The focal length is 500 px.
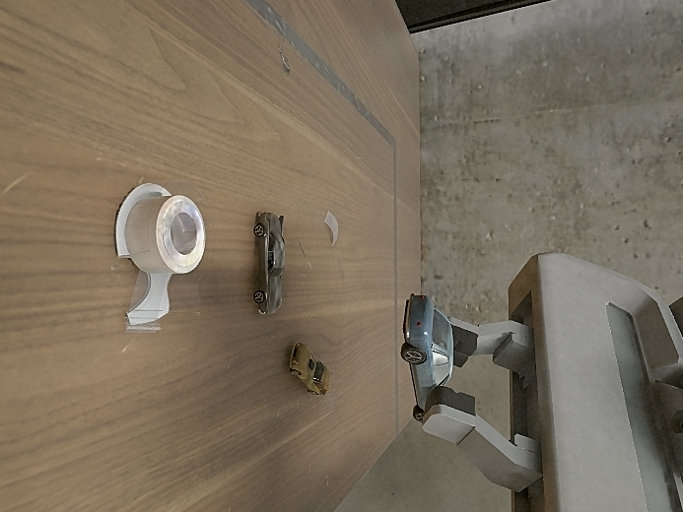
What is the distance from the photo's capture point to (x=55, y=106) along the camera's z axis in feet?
0.726

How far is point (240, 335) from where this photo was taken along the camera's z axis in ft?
1.200

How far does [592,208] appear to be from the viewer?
95.1cm

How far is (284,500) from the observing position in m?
0.427

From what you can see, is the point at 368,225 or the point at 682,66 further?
the point at 682,66

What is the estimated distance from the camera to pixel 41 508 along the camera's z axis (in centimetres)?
21.0

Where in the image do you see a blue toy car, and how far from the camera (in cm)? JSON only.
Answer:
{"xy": [423, 347], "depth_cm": 20.7}

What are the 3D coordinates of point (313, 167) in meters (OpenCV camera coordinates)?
(-0.028, -0.089, 0.506)

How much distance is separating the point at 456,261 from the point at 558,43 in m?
0.465

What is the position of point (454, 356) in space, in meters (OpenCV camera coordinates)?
(0.056, 0.050, 0.248)

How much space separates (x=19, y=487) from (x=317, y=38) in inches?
18.39

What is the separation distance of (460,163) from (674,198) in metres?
0.382

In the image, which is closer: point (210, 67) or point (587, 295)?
point (587, 295)

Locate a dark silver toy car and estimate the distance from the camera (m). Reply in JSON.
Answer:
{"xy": [266, 221], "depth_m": 0.385}

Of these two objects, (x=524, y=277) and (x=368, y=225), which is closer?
(x=524, y=277)

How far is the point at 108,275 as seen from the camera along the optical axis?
248mm

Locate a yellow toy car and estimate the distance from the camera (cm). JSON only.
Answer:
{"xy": [301, 364], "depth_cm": 43.8}

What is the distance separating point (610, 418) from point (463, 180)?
849 millimetres

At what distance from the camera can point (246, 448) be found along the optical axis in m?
0.370

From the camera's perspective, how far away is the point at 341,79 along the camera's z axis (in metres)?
0.592
